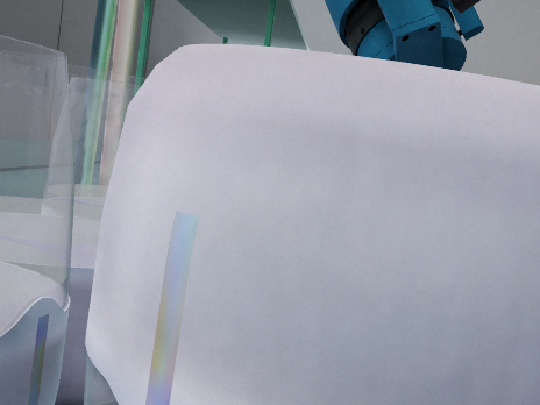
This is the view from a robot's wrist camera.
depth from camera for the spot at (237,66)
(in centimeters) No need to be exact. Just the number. 16
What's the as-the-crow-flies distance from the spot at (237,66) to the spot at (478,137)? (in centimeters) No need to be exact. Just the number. 5
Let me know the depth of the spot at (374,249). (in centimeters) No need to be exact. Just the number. 14
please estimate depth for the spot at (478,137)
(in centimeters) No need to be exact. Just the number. 14
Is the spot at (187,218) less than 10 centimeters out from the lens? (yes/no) no
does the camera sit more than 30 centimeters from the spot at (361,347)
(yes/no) no
